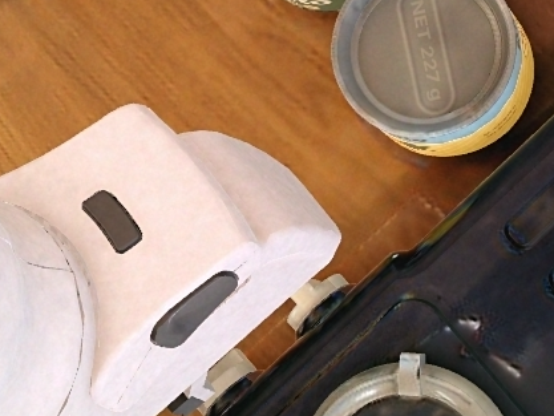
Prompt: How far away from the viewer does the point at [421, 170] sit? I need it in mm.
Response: 848 mm

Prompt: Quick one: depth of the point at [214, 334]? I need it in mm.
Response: 725 mm

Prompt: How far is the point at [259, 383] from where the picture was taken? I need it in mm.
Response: 812 mm

